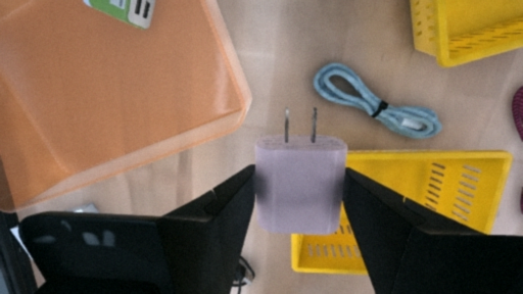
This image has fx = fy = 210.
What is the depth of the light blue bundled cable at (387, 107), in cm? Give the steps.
Real span ≈ 12.1 cm
Edge pixels: (317, 73), (438, 133)
Apparent span = sqrt((438 - 317)^2 + (133 - 73)^2) = 135 px
Distance = focal length * real span / apparent span = 210 * 12.1 / 135 = 18.8 cm
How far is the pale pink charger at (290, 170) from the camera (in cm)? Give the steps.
Real span ≈ 4.1 cm
Edge pixels: (255, 170), (345, 170)
Apparent span = 345 - 255 = 90 px
Distance = focal length * real span / apparent span = 210 * 4.1 / 90 = 9.6 cm
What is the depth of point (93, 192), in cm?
25.5
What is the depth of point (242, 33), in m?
0.190
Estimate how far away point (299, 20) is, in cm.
18.3
